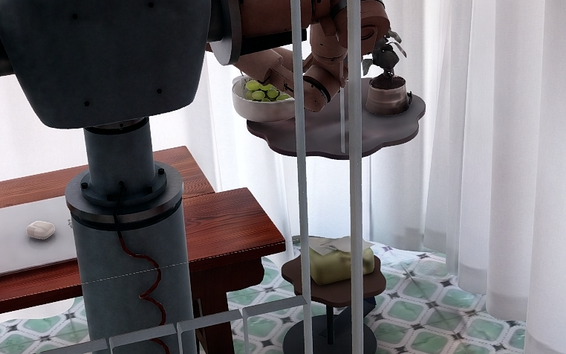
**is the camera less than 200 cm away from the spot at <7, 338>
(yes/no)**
No.

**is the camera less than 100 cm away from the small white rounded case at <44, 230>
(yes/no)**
No.

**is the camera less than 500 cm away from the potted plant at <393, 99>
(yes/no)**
Yes.

